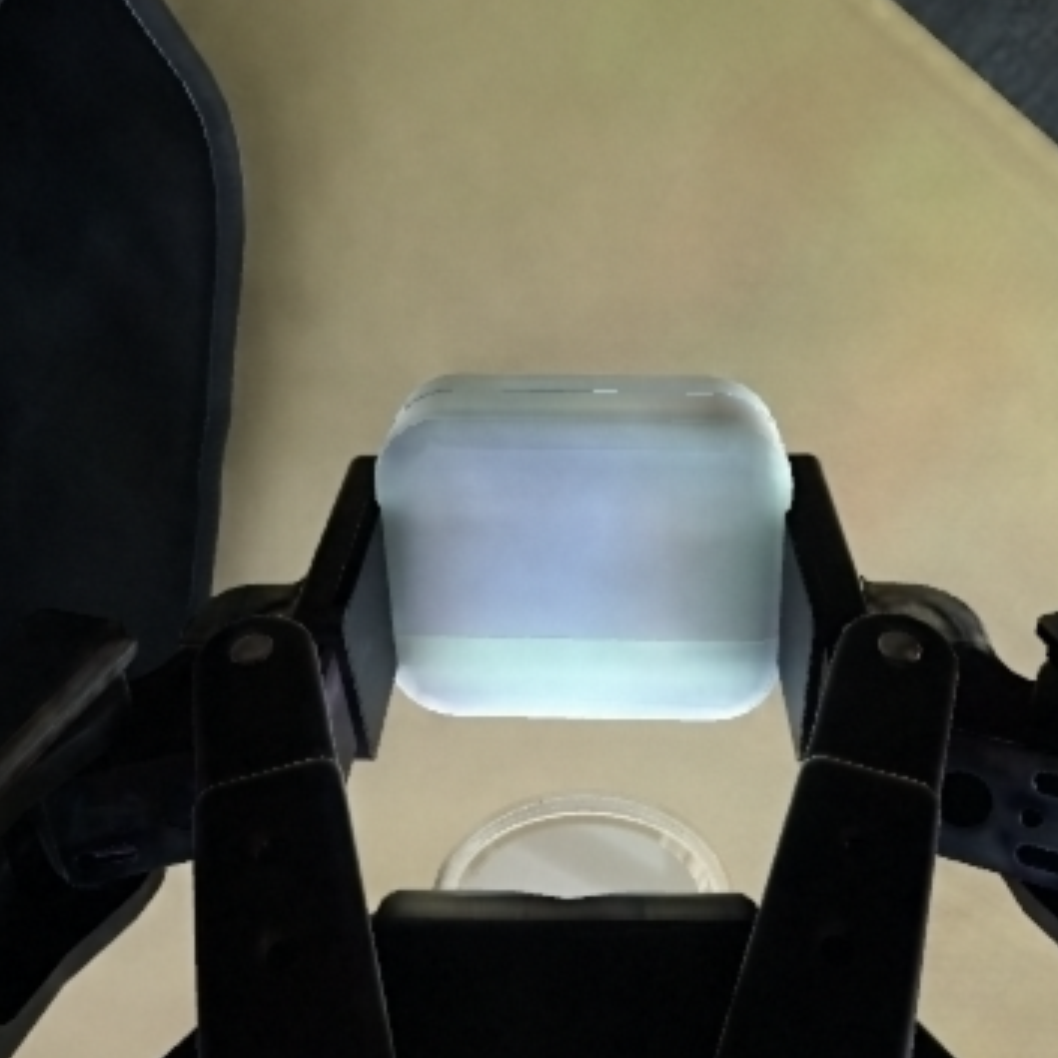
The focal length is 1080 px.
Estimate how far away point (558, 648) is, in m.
0.140
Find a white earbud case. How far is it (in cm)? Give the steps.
Location: (585, 576)
Opposite edges: (383, 542), (781, 549)
Size in the image = √((781 - 383)² + (549 - 542)²) = 398 px
Actual size ≈ 5.0 cm
Distance = focal length × actual size / size in the image = 1080 × 5.0 / 398 = 13.6 cm
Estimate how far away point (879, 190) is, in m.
0.171
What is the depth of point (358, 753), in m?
0.125
